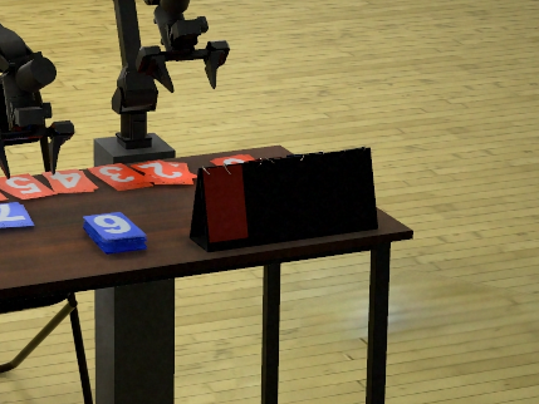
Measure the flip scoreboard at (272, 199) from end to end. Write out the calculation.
Actual size ≈ 36.3 cm
Edge pixels: (192, 211), (374, 186)
Apparent size = √((374 - 192)² + (211 - 186)²) = 184 px
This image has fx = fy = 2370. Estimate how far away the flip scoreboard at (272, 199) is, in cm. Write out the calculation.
Depth = focal length · actual size / apparent size = 2370 · 36.3 / 184 = 467.6 cm
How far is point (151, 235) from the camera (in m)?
4.543
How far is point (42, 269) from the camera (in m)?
4.365
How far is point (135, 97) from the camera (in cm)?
502.3
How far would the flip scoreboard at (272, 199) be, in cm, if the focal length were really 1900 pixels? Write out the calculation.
Depth = focal length · actual size / apparent size = 1900 · 36.3 / 184 = 374.8 cm
